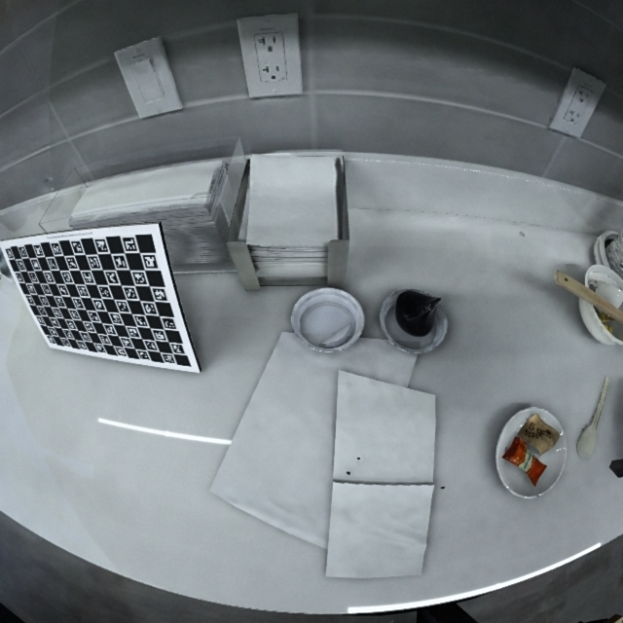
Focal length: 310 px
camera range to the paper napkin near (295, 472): 32.8 cm.
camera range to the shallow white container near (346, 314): 41.7 cm.
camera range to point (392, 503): 30.3 cm.
